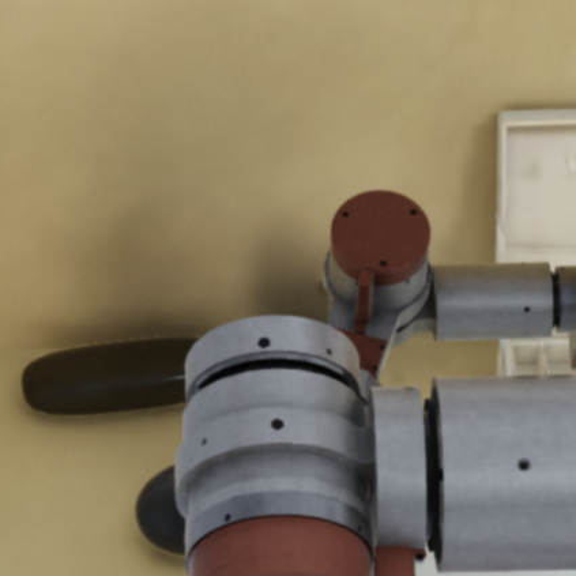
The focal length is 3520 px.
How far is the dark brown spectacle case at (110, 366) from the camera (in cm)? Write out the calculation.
Actual span ≈ 5.7 cm
Edge pixels: (108, 341), (115, 412)
Apparent span = √((115 − 108)² + (412 − 341)²) = 71 px
Distance from the camera = focal length × actual span ÷ apparent span = 3520 × 5.7 ÷ 71 = 282.6 cm
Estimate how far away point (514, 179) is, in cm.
261.0
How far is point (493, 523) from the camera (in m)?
1.798
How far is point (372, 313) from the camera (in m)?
2.345
